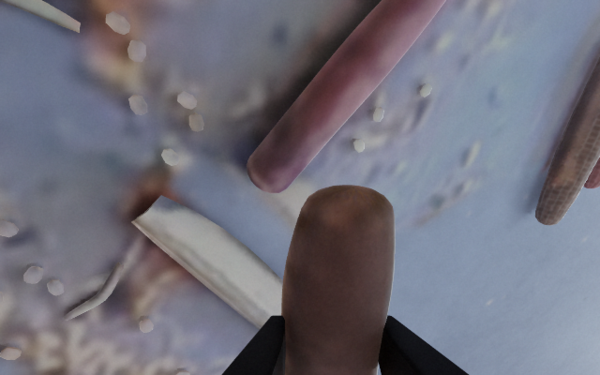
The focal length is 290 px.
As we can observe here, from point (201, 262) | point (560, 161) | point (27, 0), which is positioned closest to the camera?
point (27, 0)

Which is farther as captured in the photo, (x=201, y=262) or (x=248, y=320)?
(x=248, y=320)

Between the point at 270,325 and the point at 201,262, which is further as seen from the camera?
the point at 201,262

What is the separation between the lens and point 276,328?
73mm

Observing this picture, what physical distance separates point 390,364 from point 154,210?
4.84 inches

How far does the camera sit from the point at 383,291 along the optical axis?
6.7cm

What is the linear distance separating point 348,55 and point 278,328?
127mm

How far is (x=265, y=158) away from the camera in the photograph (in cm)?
14.3

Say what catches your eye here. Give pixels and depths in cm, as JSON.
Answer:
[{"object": "reddish-pink cob", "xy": [391, 28], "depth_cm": 14.2}, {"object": "dry husk strip", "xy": [169, 222], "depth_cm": 14.7}, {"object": "bare cob", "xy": [356, 246], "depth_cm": 6.0}, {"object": "small dry husk leaf", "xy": [45, 12], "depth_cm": 11.2}]

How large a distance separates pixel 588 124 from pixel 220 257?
31.6 centimetres

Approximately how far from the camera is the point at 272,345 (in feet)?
0.214

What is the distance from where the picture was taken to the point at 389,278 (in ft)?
0.223

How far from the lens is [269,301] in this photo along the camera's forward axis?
0.188 meters

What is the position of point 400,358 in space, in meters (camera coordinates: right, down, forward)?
(0.022, 0.038, 0.063)

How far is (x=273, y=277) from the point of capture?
19.0cm

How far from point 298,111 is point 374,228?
0.098m

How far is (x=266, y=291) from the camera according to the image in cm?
18.6

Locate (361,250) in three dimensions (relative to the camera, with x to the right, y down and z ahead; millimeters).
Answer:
(13, 13, 61)
